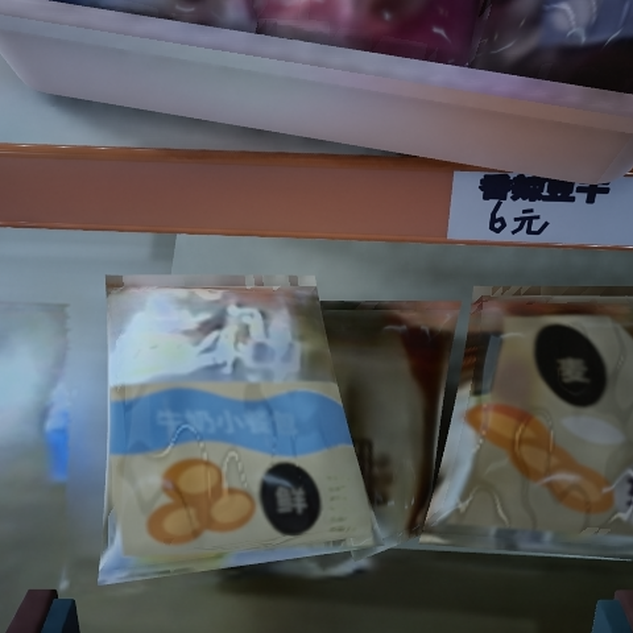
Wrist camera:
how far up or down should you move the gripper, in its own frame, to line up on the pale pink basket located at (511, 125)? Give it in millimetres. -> 23 up
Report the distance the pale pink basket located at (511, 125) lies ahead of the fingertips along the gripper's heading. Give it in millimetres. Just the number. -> 246
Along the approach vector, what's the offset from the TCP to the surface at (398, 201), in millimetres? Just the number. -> 290
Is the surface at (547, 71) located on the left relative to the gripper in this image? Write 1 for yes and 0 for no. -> 0
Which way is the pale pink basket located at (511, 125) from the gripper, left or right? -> right
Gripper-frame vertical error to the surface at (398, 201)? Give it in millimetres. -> 23 down
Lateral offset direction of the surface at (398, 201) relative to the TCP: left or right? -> right
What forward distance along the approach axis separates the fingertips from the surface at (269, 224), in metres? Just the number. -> 0.296
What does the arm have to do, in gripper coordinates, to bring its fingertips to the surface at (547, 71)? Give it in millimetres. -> 90 right, 45 up, 245 forward
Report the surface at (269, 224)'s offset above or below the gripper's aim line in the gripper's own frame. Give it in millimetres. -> 37 down
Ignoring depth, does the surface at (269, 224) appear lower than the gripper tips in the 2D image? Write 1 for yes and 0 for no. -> 0
